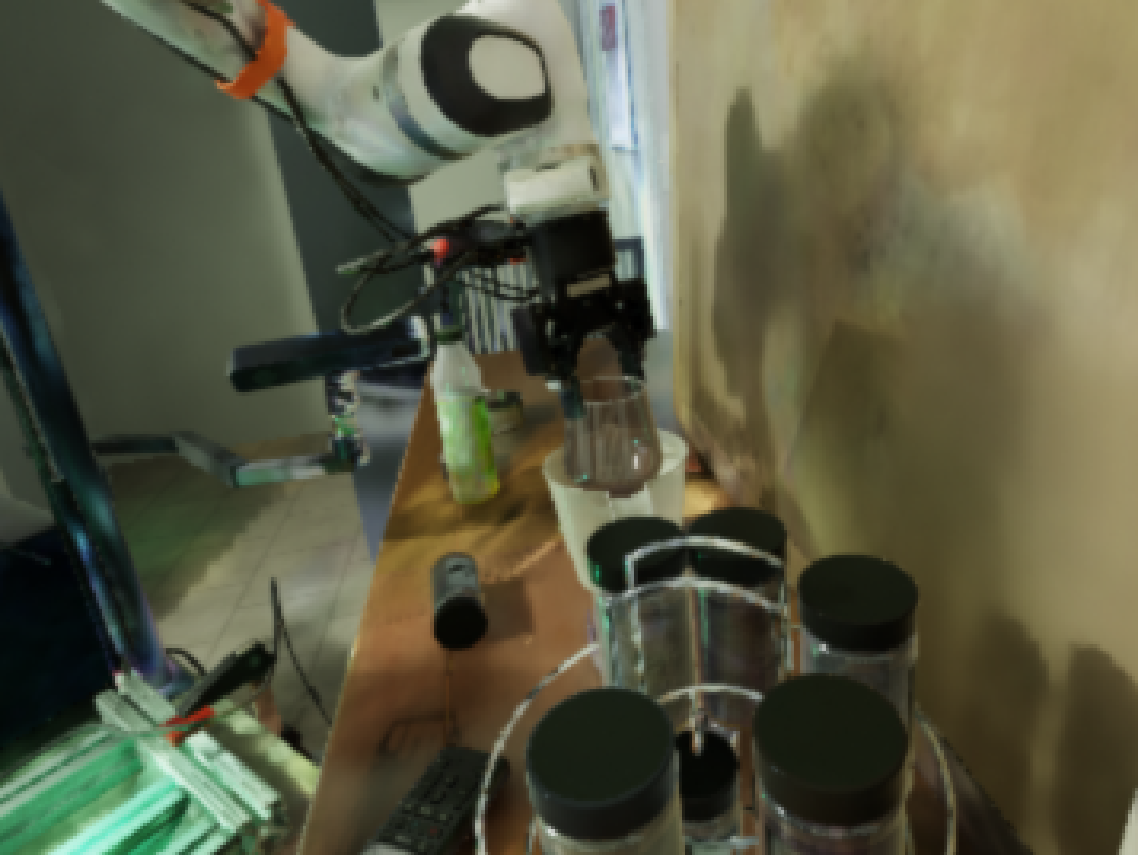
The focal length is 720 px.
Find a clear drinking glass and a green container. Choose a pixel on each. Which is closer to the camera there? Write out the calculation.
Clear drinking glass: at (607, 448), depth ≈ 61.9 cm
Green container: at (470, 406), depth ≈ 82.9 cm
Depths: 61.9 < 82.9
Answer: clear drinking glass
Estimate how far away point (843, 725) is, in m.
0.211
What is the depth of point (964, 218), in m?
0.373
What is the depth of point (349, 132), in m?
0.551
